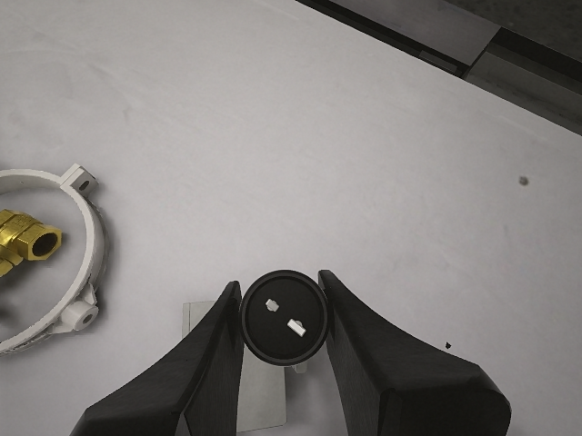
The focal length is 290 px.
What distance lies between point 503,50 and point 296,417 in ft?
1.23

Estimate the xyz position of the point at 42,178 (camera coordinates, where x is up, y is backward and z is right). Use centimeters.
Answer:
(2.7, -20.1, -17.3)

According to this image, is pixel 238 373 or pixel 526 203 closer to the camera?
pixel 238 373

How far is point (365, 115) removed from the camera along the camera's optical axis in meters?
0.27

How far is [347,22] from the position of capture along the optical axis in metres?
0.34

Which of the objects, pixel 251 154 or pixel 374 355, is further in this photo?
pixel 251 154

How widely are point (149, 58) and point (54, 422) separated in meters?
0.29

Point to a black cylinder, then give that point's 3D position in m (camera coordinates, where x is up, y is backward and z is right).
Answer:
(288, 309), at (-0.029, -0.091, -0.001)

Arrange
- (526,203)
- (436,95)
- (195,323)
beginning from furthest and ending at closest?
(436,95), (526,203), (195,323)

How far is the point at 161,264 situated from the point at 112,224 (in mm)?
49

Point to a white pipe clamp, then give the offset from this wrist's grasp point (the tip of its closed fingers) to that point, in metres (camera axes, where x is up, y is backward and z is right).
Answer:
(91, 273), offset (-0.006, -0.069, -0.127)

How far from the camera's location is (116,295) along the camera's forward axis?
196mm

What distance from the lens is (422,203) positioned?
0.801 ft

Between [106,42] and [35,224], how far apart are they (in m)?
0.19

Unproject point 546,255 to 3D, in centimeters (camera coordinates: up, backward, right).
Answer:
(-3.1, -23.7, 21.0)

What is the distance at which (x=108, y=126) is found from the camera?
24.2 centimetres

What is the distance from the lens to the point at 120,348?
0.609 feet

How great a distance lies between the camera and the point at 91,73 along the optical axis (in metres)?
0.26

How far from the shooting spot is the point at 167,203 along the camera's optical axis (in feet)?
0.73
